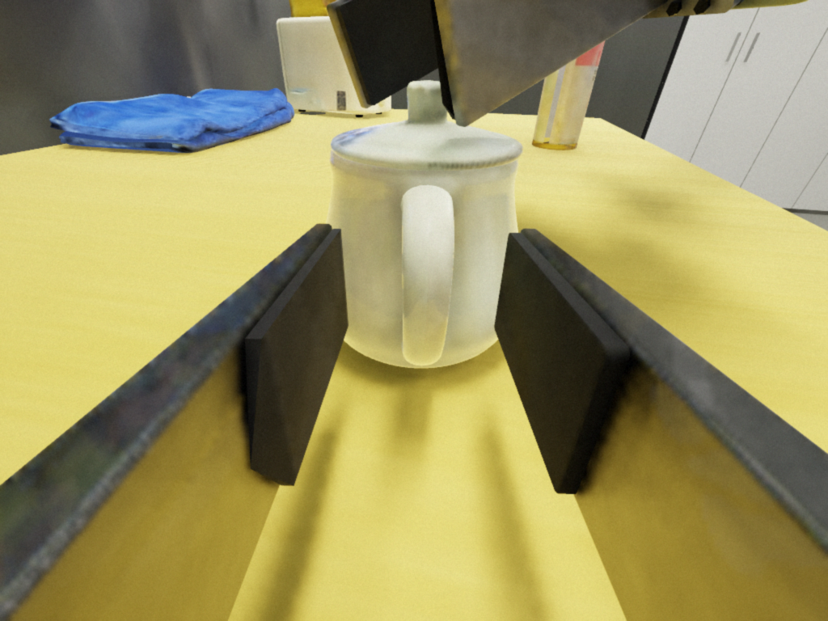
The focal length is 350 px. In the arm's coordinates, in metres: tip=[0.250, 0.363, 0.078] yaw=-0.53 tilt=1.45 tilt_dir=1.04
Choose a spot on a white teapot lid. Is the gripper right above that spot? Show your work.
White teapot lid: at (441, 137)
Where the gripper would land: (421, 340)
Error right in the picture: about 0.004 m
Error up in the picture: about 0.030 m
Picture right, in the arm's axes = (cos(yaw), sin(yaw)) = (cos(-0.53), sin(-0.53)) = (0.863, -0.506)
Picture up, in the arm's axes = (-sin(yaw), cos(yaw)) = (0.506, 0.863)
Move = error right * picture right + error up * picture up = 0.004 * (0.863, -0.506) + 0.030 * (0.506, 0.863) = (0.019, 0.024) m
New position = tip + move = (0.250, 0.363) + (0.019, 0.024) = (0.269, 0.387) m
Distance to move = sqrt(0.019^2 + 0.024^2) = 0.031 m
Lined up (within 0.02 m)? 0.031 >= 0.02, so no
